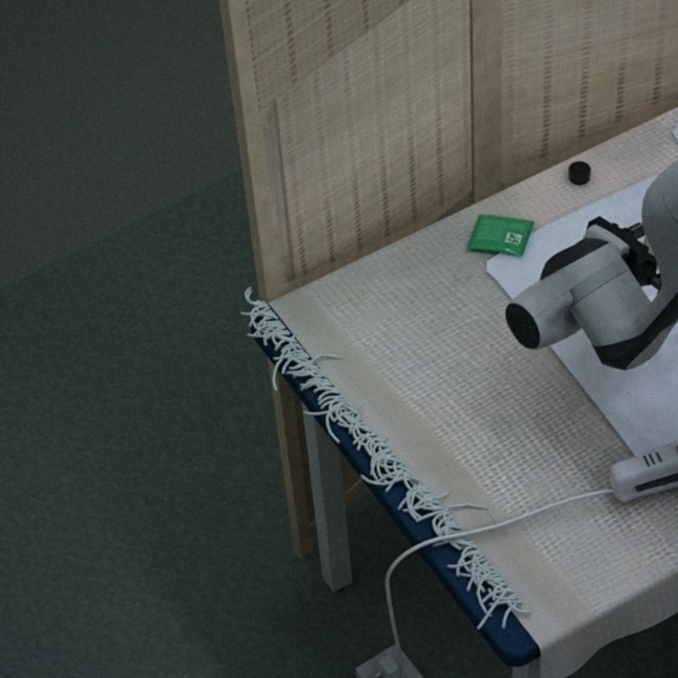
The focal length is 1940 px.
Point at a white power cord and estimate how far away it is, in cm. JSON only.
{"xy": [393, 626], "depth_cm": 277.3}
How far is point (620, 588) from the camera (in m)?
2.593
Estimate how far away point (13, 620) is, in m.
3.451
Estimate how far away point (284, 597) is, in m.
3.458
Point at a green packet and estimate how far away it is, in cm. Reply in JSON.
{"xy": [488, 228], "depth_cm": 302.9}
